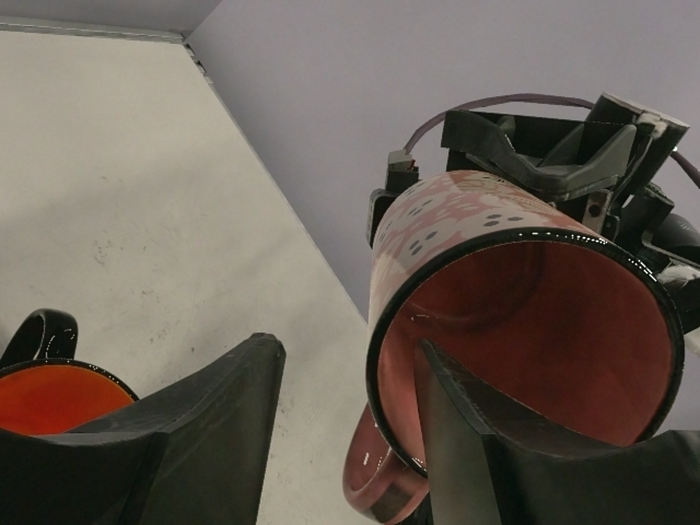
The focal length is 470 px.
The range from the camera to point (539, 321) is 214 mm.
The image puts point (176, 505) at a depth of 73 mm.
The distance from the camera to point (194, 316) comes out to 497 mm.
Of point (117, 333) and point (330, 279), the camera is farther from point (330, 279).
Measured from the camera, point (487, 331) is 238 mm away.
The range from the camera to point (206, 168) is 618 mm.
